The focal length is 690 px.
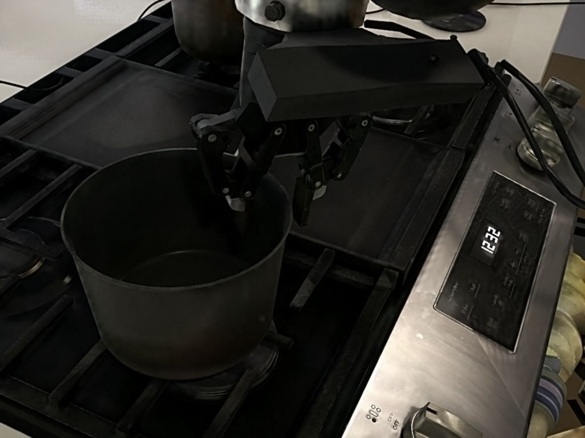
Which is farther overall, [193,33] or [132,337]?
[193,33]

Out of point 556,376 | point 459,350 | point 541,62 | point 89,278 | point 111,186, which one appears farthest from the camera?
point 541,62

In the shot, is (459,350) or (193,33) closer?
(459,350)

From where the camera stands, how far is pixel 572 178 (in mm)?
849

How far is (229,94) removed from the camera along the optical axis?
88.9cm

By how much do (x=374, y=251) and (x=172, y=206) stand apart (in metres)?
0.20

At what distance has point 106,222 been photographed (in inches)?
22.48

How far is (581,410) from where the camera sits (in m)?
0.82

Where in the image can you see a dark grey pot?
[161,214]

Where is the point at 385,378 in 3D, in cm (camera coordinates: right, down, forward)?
(7.6, 13.1, 56.4)

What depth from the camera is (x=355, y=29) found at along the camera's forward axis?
1.428ft

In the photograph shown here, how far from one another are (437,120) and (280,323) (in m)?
0.42

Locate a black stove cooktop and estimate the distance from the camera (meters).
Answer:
(9, 385), 0.531 meters

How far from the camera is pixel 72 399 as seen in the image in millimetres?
563

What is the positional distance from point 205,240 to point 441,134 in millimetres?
412

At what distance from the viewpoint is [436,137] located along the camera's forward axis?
0.90 metres

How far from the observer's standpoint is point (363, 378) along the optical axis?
567mm

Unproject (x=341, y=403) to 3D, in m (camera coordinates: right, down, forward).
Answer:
(0.039, 0.147, 0.547)

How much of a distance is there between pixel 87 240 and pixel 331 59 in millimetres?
262
